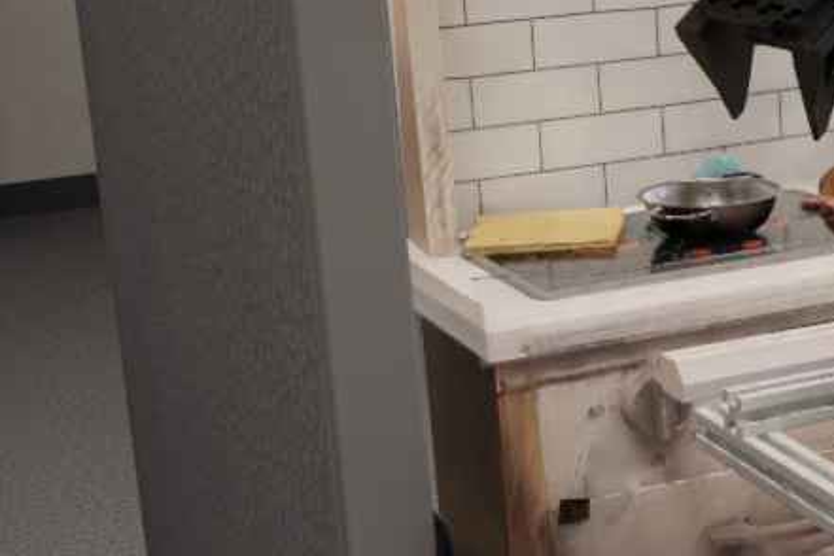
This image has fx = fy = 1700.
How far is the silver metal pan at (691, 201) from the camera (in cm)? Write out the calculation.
Physical span ≈ 8.4 cm
Edge pixels: (650, 218), (775, 197)
Apparent span = √((775 − 650)² + (218 − 197)²) = 127 px
Distance from the camera = focal length × physical span / apparent span = 1700 × 8.4 / 127 = 112.4 cm
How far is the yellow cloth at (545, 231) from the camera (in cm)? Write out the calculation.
Physical span ≈ 10.7 cm
Edge pixels: (467, 237), (623, 226)
Apparent span = √((623 − 467)² + (237 − 226)²) = 156 px
Distance from the camera = focal length × physical span / apparent span = 1700 × 10.7 / 156 = 116.6 cm
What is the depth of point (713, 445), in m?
0.834
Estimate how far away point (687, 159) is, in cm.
129.4
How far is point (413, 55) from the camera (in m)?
1.128
